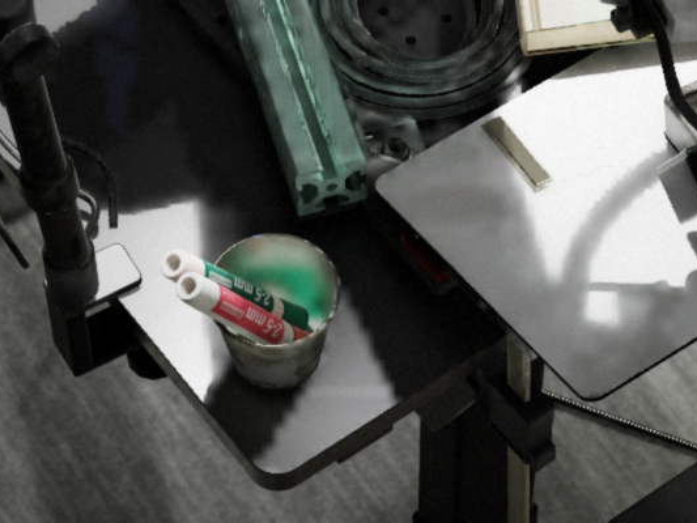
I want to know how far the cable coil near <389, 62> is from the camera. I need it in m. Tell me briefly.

About 1.8 m from the camera.

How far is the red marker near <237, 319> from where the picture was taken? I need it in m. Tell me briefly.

Looks like 1.6 m.

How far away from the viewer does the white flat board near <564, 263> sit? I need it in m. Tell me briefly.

1.7 m or so.

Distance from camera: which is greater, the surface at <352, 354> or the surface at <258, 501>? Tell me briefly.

Farther: the surface at <258, 501>

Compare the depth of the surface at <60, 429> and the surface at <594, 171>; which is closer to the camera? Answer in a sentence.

Pretty sure it's the surface at <594, 171>.

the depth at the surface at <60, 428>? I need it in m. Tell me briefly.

2.8 m or so.

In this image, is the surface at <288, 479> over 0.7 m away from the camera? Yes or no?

yes

